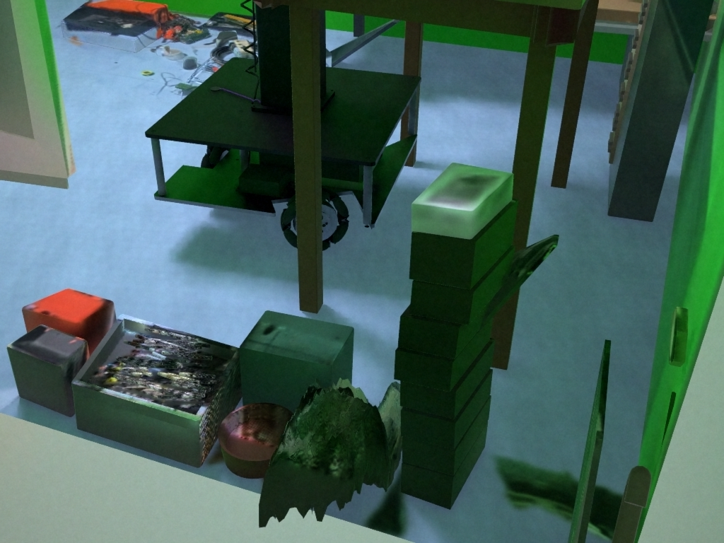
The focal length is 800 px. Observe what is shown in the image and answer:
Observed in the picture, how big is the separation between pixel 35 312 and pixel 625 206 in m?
1.55

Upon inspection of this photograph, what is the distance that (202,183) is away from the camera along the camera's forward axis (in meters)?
2.06

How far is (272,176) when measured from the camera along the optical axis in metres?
2.02

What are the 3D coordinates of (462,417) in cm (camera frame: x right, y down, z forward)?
(16.4, 23.8, 131.1)

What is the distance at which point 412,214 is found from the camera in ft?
3.64

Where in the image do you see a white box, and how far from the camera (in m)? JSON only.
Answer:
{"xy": [476, 198], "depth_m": 1.109}

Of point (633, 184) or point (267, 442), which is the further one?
point (633, 184)

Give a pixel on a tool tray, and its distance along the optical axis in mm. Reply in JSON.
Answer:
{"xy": [173, 404], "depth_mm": 1483}

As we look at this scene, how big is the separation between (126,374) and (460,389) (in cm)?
65.3

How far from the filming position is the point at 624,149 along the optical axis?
215.3 centimetres

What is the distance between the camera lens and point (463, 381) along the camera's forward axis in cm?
127.1

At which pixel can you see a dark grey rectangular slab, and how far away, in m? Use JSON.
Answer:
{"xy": [658, 97], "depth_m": 2.057}

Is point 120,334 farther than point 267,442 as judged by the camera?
Yes

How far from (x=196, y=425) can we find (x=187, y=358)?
0.21 metres

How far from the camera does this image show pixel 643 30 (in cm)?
216.7

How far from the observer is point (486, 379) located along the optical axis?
1390 mm

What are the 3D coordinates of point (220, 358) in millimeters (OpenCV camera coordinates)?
(-281, 174, 1598)

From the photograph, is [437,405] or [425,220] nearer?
[425,220]

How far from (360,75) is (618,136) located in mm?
772

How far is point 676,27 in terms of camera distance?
195.5 centimetres
